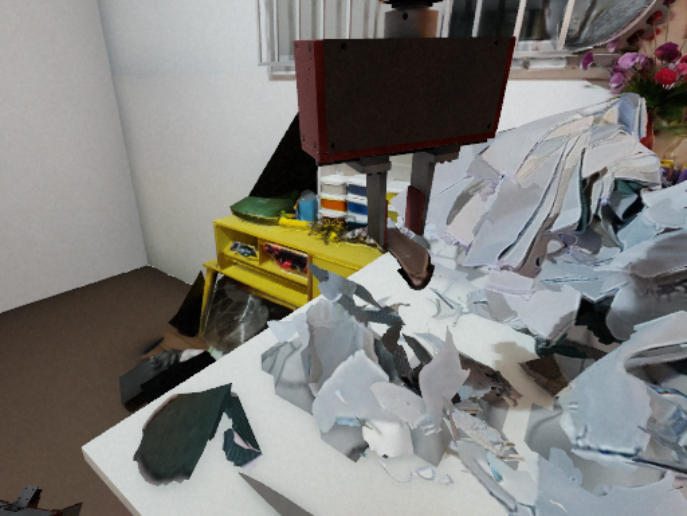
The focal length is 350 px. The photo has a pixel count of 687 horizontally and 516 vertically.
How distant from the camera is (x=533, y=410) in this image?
1.239 ft

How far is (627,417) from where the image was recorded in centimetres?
29.2

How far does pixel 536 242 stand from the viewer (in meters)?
0.557

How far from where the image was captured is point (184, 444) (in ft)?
1.016

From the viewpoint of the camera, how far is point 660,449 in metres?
0.320

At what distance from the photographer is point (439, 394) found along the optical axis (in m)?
0.291

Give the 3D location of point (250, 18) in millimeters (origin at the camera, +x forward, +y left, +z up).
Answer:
(1463, 388, 998)

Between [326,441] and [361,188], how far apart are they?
101.8 cm

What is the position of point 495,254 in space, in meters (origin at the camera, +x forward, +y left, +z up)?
(0.568, -0.246, 0.005)

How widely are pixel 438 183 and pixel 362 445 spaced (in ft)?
1.745

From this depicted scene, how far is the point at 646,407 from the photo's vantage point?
28.6 centimetres

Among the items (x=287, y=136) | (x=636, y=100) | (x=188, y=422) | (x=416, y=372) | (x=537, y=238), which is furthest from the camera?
(x=287, y=136)

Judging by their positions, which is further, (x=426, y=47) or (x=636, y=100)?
(x=636, y=100)

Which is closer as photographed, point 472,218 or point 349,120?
point 349,120

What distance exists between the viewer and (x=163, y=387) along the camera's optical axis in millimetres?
1373

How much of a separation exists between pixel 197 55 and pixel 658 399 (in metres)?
2.025

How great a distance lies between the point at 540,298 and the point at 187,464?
0.478 meters
